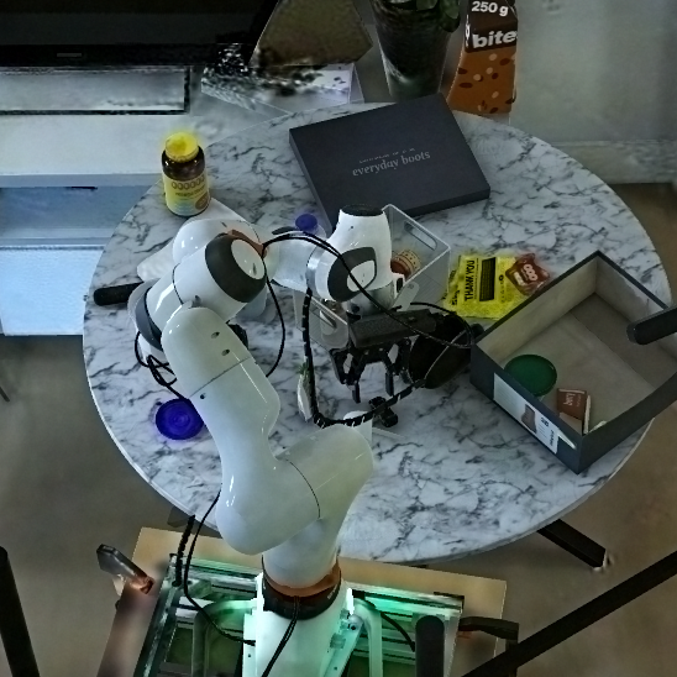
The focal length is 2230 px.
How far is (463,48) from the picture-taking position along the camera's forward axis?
431.0 cm

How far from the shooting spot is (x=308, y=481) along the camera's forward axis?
317.2 cm

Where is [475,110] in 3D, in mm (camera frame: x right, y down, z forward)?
(274, -457, 4481)

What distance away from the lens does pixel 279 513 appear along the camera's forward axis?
3.149 m

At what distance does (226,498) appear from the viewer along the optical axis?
10.367 ft

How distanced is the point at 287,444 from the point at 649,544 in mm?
1039

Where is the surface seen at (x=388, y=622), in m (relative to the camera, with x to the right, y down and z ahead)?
(0.078, 0.439, 3.461)

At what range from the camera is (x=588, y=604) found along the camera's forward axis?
2.868 meters

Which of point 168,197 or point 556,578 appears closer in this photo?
point 168,197

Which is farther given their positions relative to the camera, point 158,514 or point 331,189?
point 158,514

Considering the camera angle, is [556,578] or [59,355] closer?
[556,578]

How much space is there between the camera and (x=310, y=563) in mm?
3275

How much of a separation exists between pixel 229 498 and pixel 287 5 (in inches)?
58.87

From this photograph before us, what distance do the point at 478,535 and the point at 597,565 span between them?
0.858 meters

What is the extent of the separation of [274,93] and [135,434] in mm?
947

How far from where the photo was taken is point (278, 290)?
4026 mm

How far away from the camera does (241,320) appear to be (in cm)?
398.6

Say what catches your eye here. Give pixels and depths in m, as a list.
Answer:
- dark grey box lid (423, 141): 4.204 m
- orange package (487, 48): 4.289 m
- yellow capped jar (179, 185): 4.067 m
